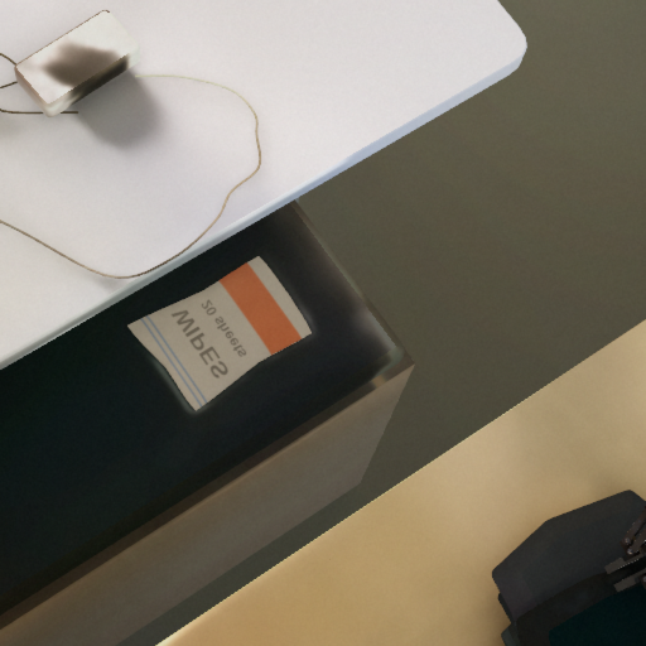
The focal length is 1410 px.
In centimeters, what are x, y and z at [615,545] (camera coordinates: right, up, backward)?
(27.7, -21.1, -133.8)

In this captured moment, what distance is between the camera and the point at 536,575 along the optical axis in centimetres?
132.3

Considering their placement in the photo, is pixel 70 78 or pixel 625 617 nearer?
pixel 625 617

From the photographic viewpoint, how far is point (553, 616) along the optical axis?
1286 millimetres

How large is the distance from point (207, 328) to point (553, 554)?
18.99 inches

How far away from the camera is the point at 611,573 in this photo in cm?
126.9

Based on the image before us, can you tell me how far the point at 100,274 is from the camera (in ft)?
4.775

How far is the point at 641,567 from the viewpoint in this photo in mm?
1290

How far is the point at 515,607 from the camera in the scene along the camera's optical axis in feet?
4.294

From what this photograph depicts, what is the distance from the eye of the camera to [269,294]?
161.6 centimetres

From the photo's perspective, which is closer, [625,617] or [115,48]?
[625,617]

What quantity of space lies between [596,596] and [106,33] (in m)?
0.782

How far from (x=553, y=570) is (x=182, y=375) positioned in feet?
1.575

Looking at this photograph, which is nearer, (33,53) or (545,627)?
(545,627)

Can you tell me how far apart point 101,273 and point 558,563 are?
0.544 metres

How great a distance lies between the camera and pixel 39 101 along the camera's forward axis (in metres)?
1.499

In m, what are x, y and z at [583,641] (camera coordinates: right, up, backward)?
(0.237, -0.290, -1.283)

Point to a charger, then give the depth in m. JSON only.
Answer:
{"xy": [68, 66], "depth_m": 1.512}
